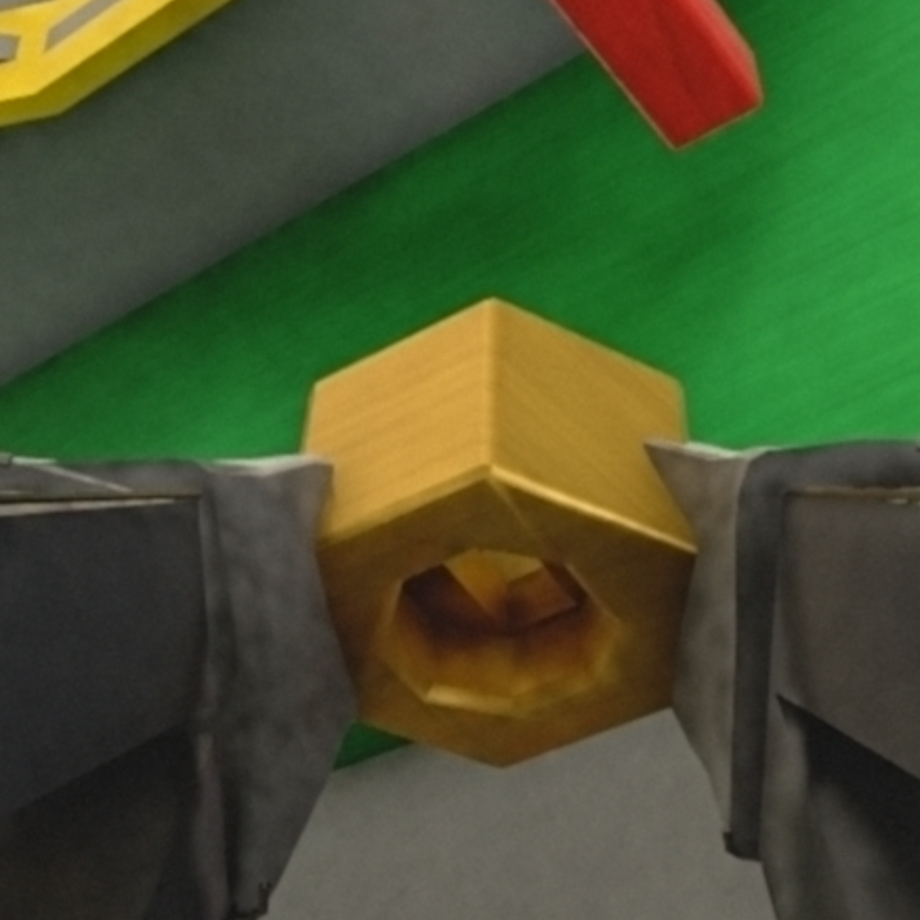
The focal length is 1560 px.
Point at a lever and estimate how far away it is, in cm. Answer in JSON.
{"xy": [658, 9], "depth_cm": 15.0}
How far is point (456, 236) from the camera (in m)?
0.20
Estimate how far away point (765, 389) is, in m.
0.16
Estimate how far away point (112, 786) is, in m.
0.07
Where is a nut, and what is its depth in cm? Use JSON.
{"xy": [559, 605], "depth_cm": 8.8}
